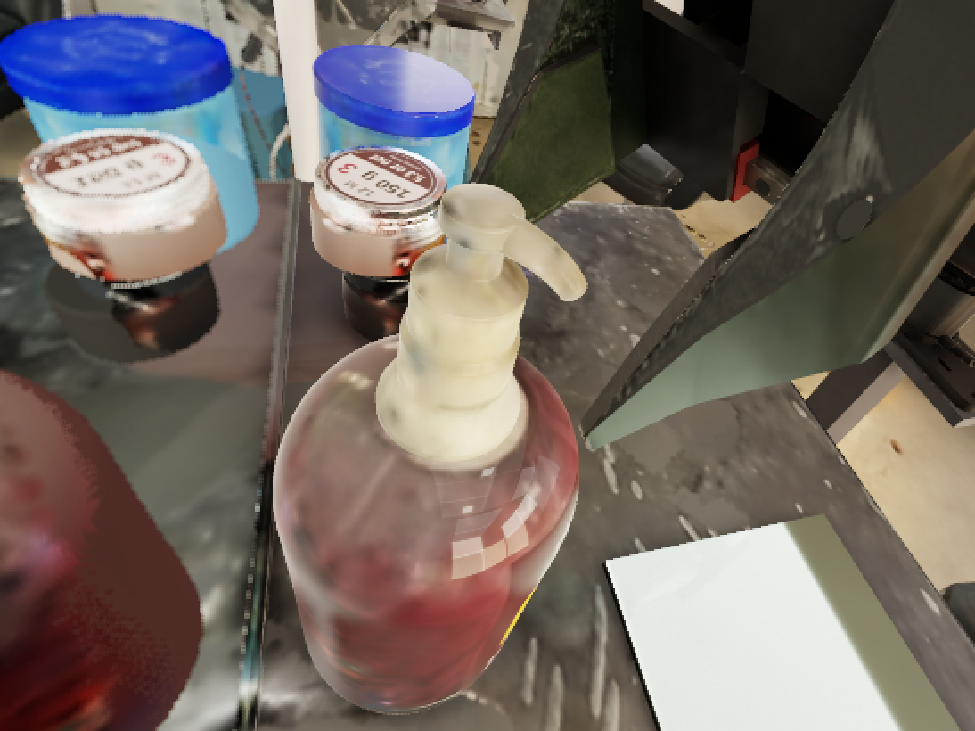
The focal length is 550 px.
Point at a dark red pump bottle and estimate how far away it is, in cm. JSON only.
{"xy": [432, 562], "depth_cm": 14.4}
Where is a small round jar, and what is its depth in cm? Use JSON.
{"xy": [346, 241], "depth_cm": 31.3}
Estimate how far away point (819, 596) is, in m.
0.322
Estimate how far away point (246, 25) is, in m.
0.282
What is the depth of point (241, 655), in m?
0.215
